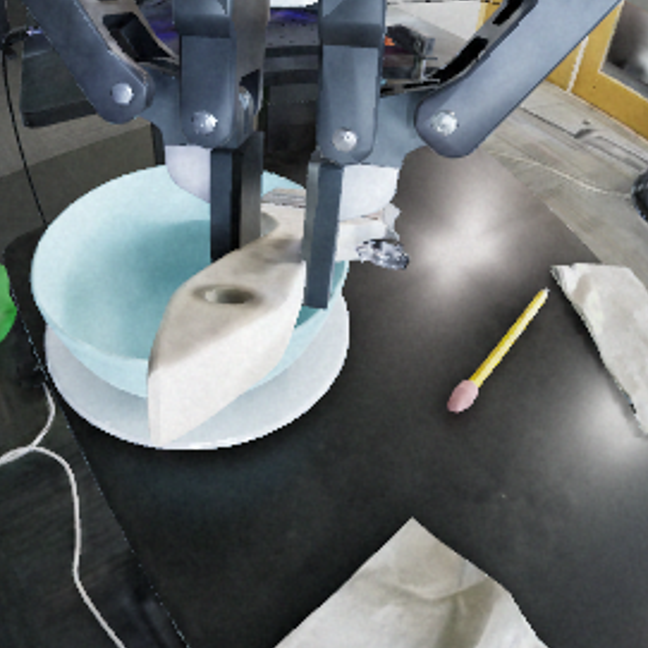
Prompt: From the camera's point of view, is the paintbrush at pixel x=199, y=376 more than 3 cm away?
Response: yes

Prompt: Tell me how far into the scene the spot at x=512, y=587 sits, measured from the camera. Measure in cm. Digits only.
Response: 22.4

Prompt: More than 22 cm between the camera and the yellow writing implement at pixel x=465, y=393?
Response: yes

